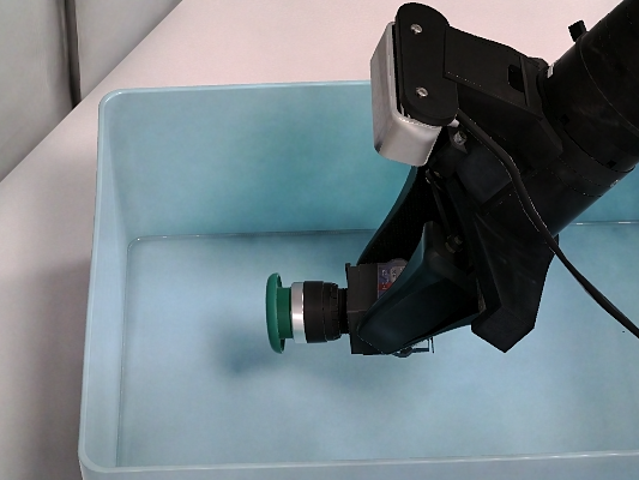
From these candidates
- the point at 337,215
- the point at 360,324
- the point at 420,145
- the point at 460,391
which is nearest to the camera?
the point at 420,145

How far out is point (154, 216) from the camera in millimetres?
1020

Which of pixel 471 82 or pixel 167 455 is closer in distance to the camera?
pixel 471 82

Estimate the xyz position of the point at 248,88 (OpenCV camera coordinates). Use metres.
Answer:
(-0.035, -0.075, 0.966)

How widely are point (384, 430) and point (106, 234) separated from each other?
0.539ft

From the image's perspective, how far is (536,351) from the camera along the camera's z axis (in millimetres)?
974

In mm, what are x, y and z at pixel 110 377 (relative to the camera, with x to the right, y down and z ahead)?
(-99, 65, 923)

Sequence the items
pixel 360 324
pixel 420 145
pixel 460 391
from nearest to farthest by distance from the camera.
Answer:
pixel 420 145 → pixel 360 324 → pixel 460 391

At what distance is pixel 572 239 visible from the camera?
102.6 centimetres

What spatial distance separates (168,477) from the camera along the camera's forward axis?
2.650 ft

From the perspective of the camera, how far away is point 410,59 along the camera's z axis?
803 mm

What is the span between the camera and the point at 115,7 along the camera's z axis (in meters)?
1.109

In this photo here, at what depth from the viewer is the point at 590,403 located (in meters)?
0.951

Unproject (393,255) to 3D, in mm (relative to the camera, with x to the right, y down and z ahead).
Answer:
(35, 7, 912)

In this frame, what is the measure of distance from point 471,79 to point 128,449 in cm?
26.3

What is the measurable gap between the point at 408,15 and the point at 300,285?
0.147m

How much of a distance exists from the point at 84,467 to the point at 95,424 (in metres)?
0.050

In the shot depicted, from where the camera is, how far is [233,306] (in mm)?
997

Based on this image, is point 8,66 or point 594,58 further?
point 8,66

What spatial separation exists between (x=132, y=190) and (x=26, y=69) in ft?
0.327

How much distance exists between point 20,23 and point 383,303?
279 mm

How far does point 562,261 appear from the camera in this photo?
0.765m

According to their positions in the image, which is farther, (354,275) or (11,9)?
(11,9)
